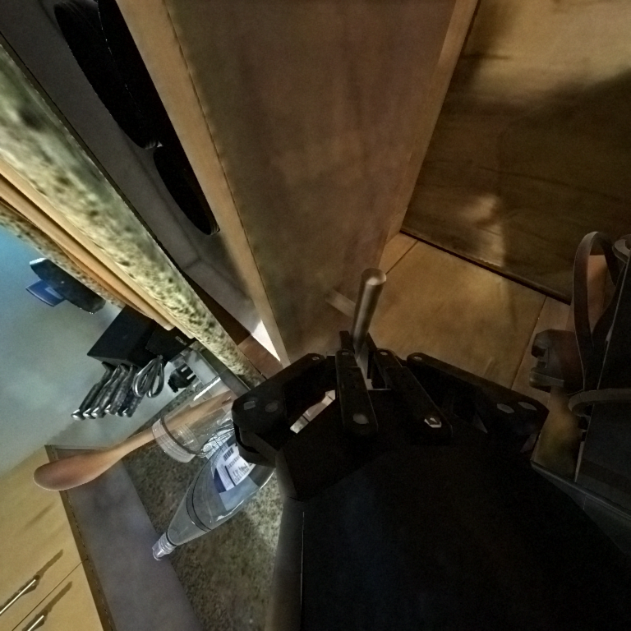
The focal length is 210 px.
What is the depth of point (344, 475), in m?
0.063
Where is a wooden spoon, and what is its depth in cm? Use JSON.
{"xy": [89, 462], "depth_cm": 34.8}
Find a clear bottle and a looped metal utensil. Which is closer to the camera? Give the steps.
Clear bottle: at (204, 512), depth ≈ 36.8 cm
Looped metal utensil: at (149, 389), depth ≈ 55.3 cm
Compare the depths: 36.8 < 55.3
Closer: clear bottle
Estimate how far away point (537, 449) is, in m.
0.138
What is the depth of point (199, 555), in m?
0.753
